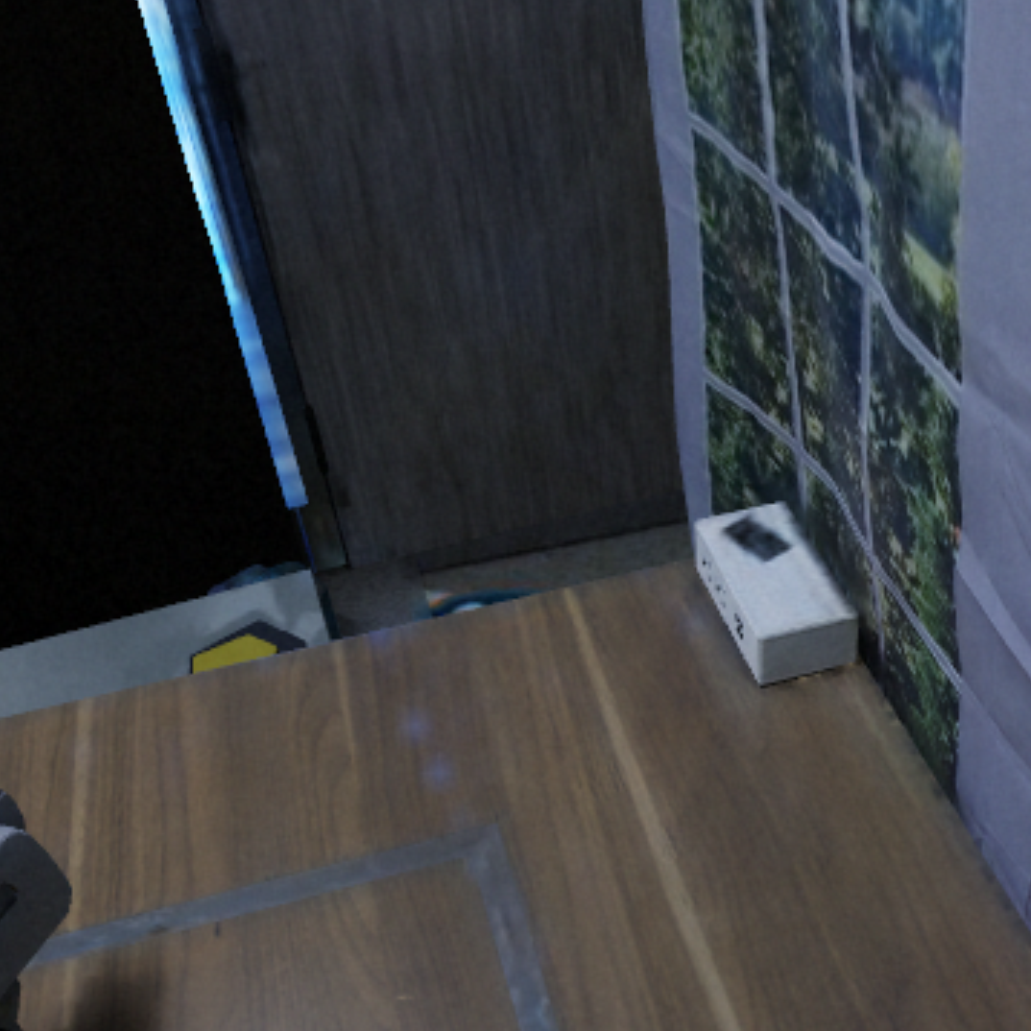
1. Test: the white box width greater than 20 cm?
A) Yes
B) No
B
